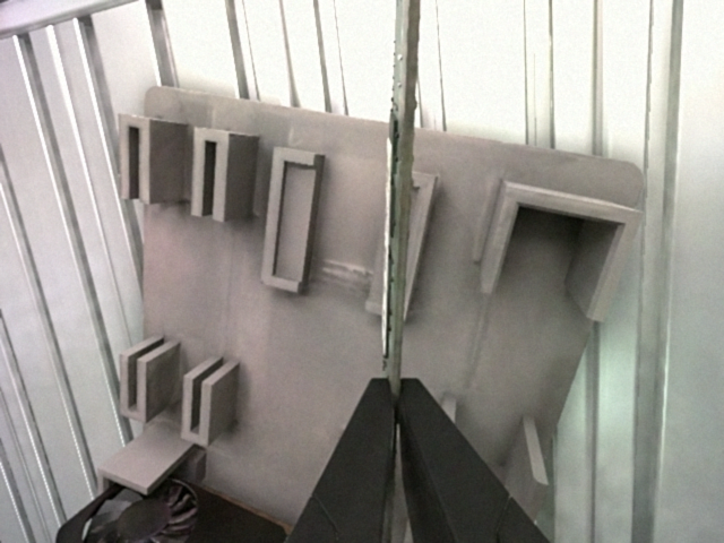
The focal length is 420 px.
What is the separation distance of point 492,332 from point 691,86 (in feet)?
0.362

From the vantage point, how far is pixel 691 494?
6.96 inches

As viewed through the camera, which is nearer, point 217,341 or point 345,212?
point 345,212

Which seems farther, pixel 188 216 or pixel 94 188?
pixel 94 188

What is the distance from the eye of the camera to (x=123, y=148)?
6.83 inches

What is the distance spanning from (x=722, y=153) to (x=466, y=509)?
0.524 ft

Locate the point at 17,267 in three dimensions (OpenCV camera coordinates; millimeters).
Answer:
(-206, -2, 251)

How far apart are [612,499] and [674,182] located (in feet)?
0.452

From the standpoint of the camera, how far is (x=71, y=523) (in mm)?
184

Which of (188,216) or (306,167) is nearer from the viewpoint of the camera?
(306,167)

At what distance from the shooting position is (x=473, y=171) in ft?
0.528

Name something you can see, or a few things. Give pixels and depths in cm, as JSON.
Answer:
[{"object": "green ram stick", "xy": [411, 20], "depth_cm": 5.7}]

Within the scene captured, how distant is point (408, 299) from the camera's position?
0.550ft

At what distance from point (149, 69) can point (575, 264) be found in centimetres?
20.4

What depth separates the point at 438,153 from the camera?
6.40 inches

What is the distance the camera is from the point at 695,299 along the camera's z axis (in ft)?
0.521

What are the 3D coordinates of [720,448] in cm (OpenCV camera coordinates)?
(14.4, 7.1, 16.9)

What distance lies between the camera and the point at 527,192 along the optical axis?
121 millimetres
